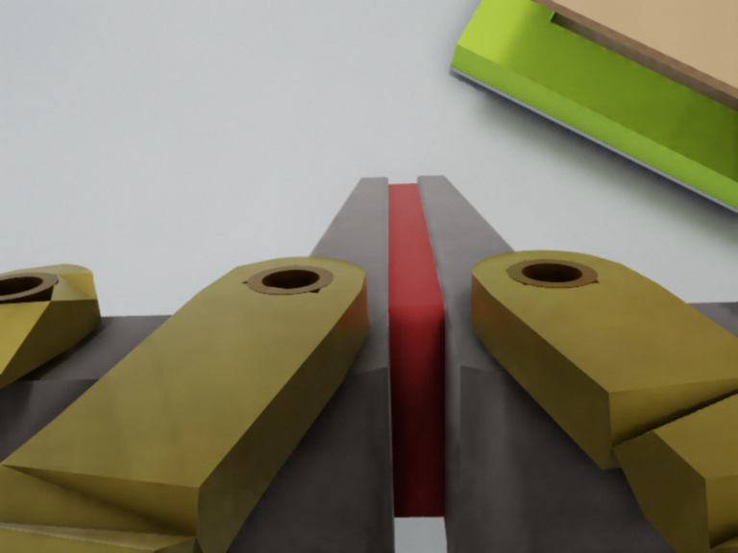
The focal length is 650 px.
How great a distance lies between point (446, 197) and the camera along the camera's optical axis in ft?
0.296

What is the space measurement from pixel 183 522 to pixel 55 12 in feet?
0.686

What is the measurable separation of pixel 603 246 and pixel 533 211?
0.021 metres

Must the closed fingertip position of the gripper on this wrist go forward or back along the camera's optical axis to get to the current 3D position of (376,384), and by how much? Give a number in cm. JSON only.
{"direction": "back", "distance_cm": 6.6}

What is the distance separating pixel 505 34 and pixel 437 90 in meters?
0.024

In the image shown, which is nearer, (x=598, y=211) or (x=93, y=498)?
(x=93, y=498)

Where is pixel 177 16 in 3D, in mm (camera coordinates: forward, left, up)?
(193, 57, 77)

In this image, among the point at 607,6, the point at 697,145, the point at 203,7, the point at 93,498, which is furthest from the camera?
the point at 203,7

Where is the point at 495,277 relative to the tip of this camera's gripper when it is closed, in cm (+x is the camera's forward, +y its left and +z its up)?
(-6.5, -0.3, -0.5)

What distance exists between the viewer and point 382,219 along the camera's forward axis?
0.261 ft

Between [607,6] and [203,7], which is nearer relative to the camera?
[607,6]

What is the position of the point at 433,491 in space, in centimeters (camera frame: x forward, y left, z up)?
(5.9, -0.6, -2.0)

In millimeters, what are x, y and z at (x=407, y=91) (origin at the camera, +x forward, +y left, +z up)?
(188, -11, 54)

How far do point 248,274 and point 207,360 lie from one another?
14mm

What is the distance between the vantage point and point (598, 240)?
179mm

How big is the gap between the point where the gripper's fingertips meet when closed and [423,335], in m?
0.055

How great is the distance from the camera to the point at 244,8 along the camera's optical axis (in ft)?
0.636

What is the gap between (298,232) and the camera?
0.586 ft

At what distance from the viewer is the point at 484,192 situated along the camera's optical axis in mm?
182

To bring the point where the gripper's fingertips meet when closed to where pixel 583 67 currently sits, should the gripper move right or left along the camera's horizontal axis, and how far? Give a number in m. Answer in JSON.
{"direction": "right", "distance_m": 0.052}

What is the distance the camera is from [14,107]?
0.609 ft

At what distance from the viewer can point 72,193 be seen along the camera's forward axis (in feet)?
0.591

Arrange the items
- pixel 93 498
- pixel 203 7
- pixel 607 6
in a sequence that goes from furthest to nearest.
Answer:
pixel 203 7 > pixel 607 6 > pixel 93 498

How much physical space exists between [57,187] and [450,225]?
0.144m

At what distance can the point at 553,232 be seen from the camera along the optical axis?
17.9 centimetres

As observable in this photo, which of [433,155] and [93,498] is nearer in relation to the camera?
[93,498]
